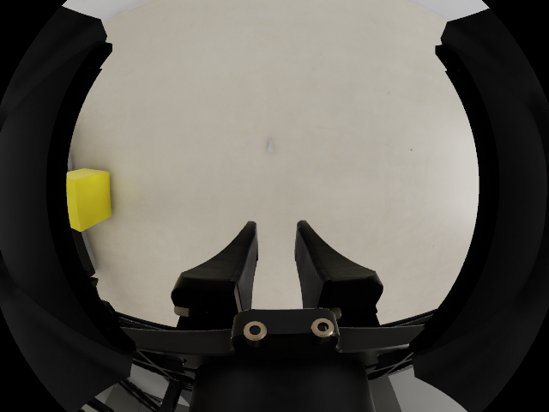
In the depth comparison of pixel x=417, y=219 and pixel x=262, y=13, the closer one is pixel x=262, y=13.
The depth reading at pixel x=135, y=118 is eighteen centimetres.
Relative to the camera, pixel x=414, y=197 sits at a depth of twenty centimetres.
